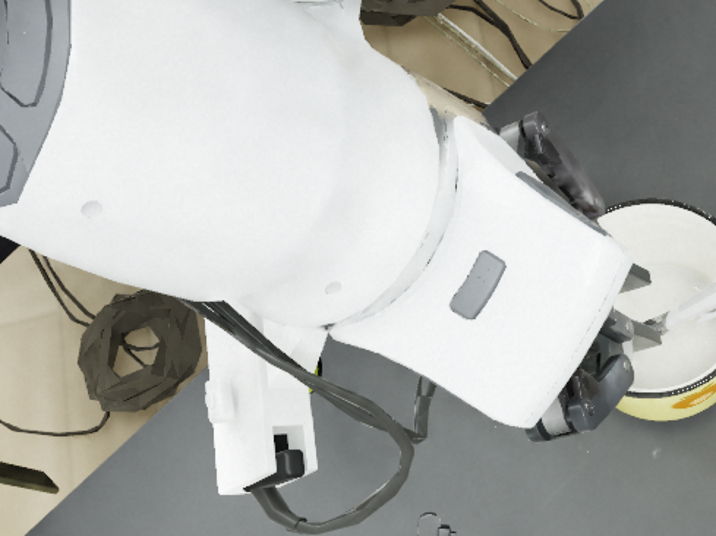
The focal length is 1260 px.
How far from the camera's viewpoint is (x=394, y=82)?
1.197 ft

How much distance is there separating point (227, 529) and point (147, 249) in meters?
0.407

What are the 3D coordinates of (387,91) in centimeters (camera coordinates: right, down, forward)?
(0.8, -5.0, 35.9)

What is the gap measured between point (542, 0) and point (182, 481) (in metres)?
1.021

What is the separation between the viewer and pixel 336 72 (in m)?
0.330

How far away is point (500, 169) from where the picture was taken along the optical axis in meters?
0.367

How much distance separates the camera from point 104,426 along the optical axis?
1565 millimetres

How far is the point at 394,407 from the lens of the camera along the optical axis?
26.73 inches

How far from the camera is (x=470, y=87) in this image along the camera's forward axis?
1.557m

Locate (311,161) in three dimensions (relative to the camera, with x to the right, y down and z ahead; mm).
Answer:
(-12, -27, 319)

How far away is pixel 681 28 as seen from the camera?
69.6cm

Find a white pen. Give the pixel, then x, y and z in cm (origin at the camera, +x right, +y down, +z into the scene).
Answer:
(712,299), at (16.0, 1.4, 55.8)

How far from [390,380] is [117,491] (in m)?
0.167

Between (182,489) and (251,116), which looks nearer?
(251,116)

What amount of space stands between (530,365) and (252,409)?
0.405 ft

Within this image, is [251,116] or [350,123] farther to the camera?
[350,123]

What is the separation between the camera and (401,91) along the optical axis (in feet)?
1.193
